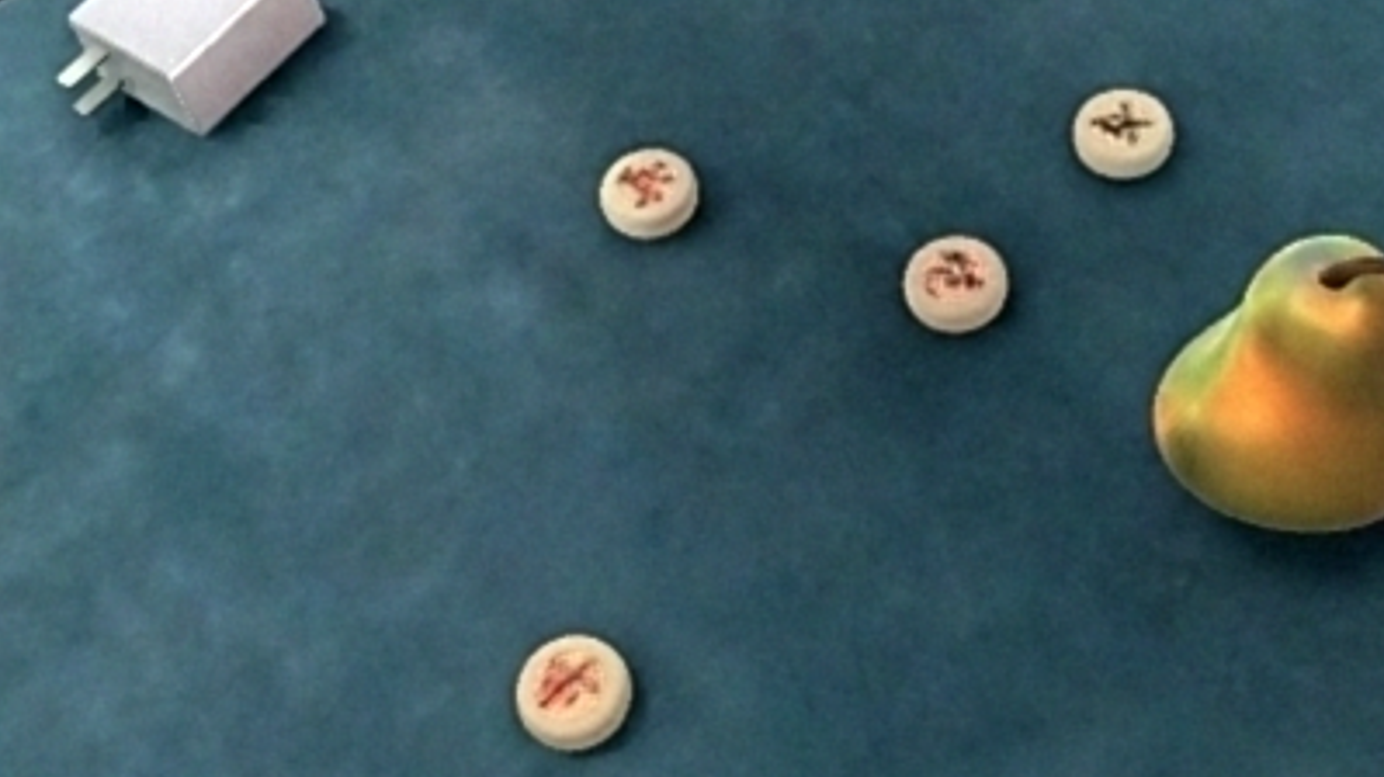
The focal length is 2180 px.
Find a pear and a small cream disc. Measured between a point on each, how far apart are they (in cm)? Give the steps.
Pear: at (1292, 393), depth ~ 46.6 cm
Small cream disc: at (594, 688), depth ~ 50.6 cm
Difference in the image plane ~ 16.9 cm
Depth difference = 50.6 - 46.6 = 4.0 cm
Distance = sqrt(difference in the image plane**2 + depth difference**2) = sqrt(16.9**2 + 4.0**2) = 17.4 cm
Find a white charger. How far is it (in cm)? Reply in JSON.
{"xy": [185, 1], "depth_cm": 63.4}
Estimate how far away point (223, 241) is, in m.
0.614
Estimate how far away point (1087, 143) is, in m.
0.587
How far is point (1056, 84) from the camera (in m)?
0.612
